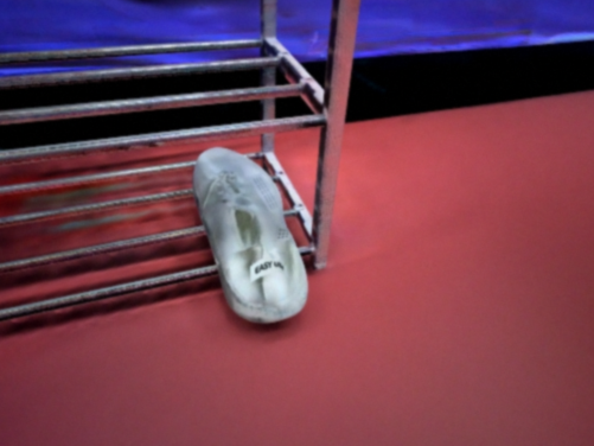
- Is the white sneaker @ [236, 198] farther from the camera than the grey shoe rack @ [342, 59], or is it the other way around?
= white sneaker
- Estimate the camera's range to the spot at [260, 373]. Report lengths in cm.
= 39.5
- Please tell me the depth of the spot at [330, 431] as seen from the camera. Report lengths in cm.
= 35.7
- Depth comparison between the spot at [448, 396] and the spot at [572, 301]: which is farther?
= spot at [572, 301]
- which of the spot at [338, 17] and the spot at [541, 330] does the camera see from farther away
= spot at [541, 330]
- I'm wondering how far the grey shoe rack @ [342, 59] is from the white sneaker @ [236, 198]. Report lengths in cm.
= 19.1
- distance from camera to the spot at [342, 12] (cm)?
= 31.1
